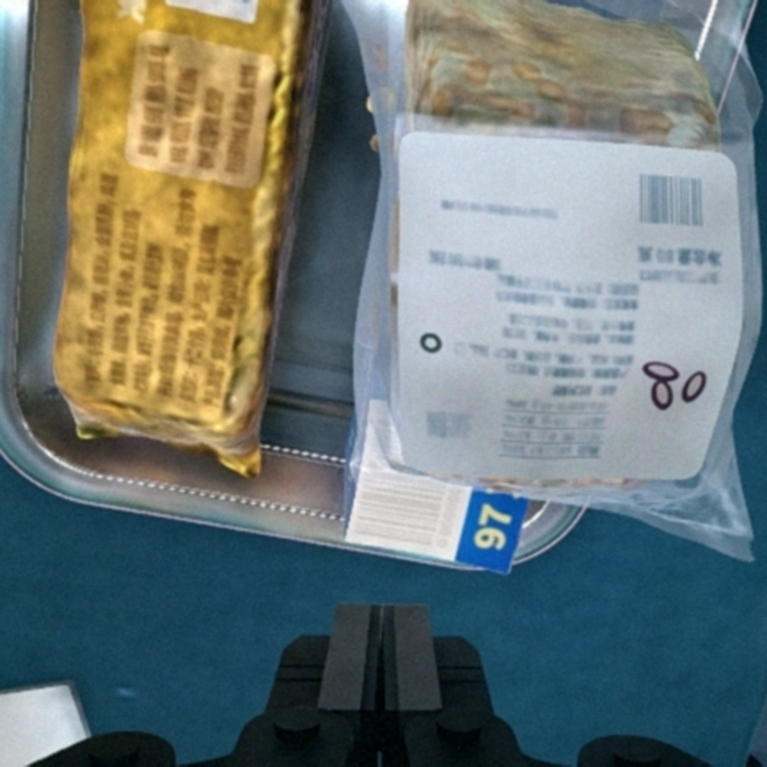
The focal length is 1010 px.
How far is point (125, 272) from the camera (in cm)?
24.1
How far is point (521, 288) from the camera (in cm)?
18.5
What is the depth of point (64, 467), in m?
0.304
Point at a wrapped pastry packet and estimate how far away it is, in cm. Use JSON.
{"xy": [631, 169], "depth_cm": 18.0}
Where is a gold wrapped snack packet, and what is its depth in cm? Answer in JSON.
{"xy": [190, 235], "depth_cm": 23.8}
